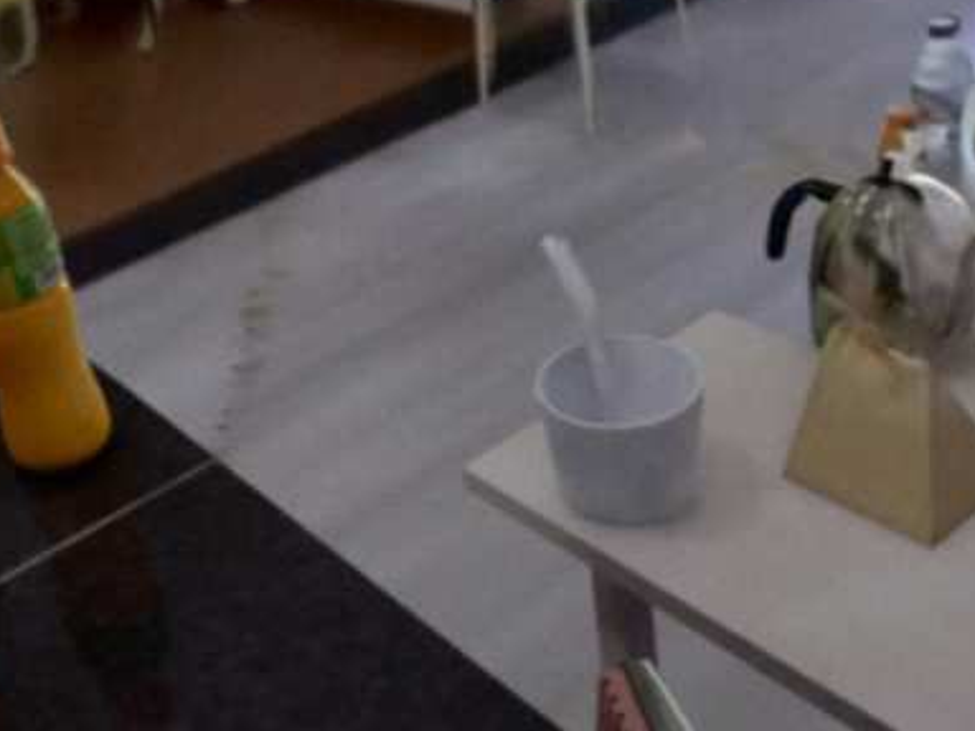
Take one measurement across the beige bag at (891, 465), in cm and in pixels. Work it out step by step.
Real span: about 13.0 cm
Edges: (866, 517), (938, 373)
Span in the image = sqrt((938 - 866)^2 + (517 - 373)^2) = 161 px
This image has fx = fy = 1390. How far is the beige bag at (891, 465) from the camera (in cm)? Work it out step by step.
Distance = focal length * real span / span in the image = 1390 * 13.0 / 161 = 112.2 cm
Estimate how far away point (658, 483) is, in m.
1.14
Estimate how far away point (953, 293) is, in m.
1.19
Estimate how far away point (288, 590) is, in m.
0.53
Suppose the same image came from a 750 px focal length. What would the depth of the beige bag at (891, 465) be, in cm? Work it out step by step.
Distance = focal length * real span / span in the image = 750 * 13.0 / 161 = 60.6 cm
